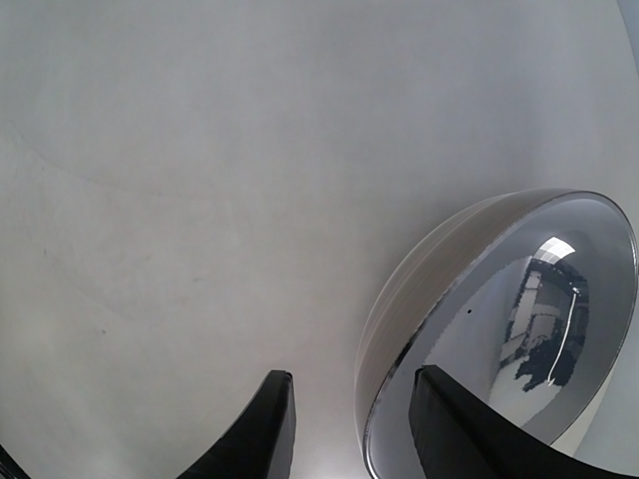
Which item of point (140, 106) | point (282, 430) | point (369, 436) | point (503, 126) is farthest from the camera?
point (503, 126)

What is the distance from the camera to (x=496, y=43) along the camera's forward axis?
11.7 cm

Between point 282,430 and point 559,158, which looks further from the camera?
point 559,158

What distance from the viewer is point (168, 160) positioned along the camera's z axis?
0.373ft

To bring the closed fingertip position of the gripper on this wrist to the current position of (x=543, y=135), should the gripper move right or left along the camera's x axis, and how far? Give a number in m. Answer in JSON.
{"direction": "right", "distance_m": 0.117}

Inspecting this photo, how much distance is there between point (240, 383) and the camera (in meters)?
0.144

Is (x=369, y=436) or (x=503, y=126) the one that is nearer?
(x=369, y=436)

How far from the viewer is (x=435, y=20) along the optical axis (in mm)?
112

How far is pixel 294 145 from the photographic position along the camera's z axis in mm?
120

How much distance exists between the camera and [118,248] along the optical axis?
119 mm

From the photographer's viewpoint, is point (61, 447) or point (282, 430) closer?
point (282, 430)

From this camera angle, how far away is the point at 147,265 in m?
0.123

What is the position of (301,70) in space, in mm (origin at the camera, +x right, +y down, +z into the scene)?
(-8, -70, 112)

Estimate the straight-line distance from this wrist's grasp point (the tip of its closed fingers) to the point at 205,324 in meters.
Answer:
0.084

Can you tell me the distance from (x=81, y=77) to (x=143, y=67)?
1.38 inches

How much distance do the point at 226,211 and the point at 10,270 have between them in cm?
14.5

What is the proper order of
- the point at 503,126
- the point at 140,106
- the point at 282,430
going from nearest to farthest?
the point at 282,430
the point at 140,106
the point at 503,126

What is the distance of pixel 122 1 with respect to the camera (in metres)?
0.090

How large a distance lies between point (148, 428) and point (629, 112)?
424 mm

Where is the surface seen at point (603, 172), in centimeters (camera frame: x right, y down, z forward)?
(20.2, -4.8, 14.6)

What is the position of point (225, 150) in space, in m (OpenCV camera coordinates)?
(-0.038, -0.036, 0.116)

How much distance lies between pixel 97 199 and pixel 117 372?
0.096 m

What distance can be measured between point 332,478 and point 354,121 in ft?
0.758

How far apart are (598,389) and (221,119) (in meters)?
0.225

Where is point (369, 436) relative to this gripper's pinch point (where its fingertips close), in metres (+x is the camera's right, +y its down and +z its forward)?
(0.004, 0.013, -0.005)

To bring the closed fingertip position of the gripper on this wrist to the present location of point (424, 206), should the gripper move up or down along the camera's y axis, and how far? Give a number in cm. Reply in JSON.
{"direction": "up", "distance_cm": 5.9}

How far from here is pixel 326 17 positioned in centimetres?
10.7
